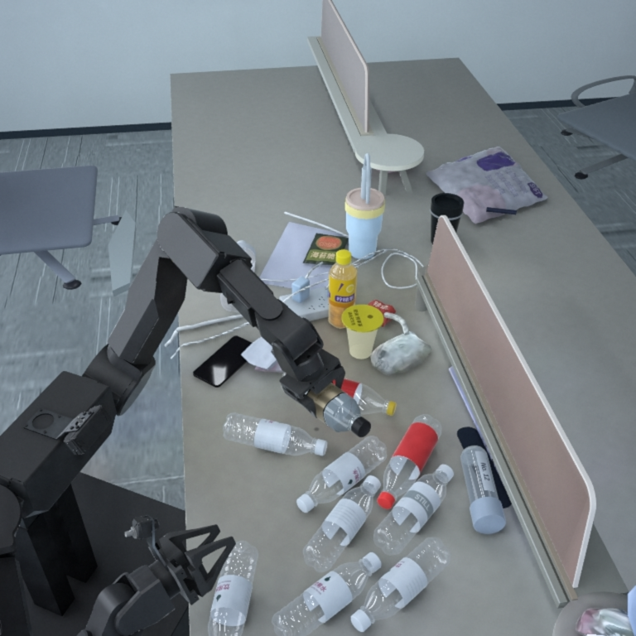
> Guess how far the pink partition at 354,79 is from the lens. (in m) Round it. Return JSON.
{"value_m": 2.4}
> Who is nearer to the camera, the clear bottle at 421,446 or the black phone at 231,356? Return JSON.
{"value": "clear bottle"}
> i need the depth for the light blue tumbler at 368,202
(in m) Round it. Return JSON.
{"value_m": 1.9}
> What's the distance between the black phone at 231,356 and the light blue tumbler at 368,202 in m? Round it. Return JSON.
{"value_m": 0.5}
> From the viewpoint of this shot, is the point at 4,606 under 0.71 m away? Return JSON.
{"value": false}
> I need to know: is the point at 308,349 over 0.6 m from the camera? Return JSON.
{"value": true}
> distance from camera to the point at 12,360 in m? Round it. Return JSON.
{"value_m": 2.8}
